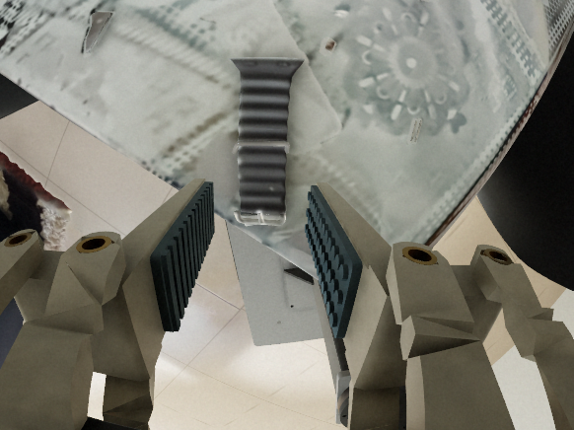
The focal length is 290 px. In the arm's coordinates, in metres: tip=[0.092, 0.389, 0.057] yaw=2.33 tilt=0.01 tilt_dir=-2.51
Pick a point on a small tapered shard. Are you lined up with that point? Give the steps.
Small tapered shard: at (103, 17)
Where the gripper would land: (261, 180)
Error right in the image ≈ -0.084 m
Error up in the image ≈ 0.091 m
Image right, in the arm's axes = (cos(yaw), sin(yaw)) = (cos(2.33), sin(2.33)) = (-0.688, 0.725)
Image up, in the arm's axes = (-sin(yaw), cos(yaw)) = (-0.725, -0.688)
Move = error right × image right + error up × image up = -0.084 × (-0.688, 0.725) + 0.091 × (-0.725, -0.688) = (-0.008, -0.124) m
Target = tip + move = (0.092, 0.389) + (-0.008, -0.124) = (0.084, 0.265) m
Distance to move = √((-0.008)² + (-0.124)²) = 0.124 m
Lined up (within 0.02 m)? 0.124 ≥ 0.02, so no
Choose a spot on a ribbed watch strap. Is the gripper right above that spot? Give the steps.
Ribbed watch strap: at (265, 87)
Where the gripper would land: (261, 180)
Error right in the image ≈ 0.001 m
Error up in the image ≈ 0.046 m
Image right, in the arm's axes = (cos(yaw), sin(yaw)) = (cos(2.33), sin(2.33)) = (-0.688, 0.725)
Image up, in the arm's axes = (-sin(yaw), cos(yaw)) = (-0.725, -0.688)
Move = error right × image right + error up × image up = 0.001 × (-0.688, 0.725) + 0.046 × (-0.725, -0.688) = (-0.034, -0.031) m
Target = tip + move = (0.092, 0.389) + (-0.034, -0.031) = (0.058, 0.358) m
Distance to move = √((-0.034)² + (-0.031)²) = 0.046 m
Lined up (within 0.02 m)? 0.046 ≥ 0.02, so no
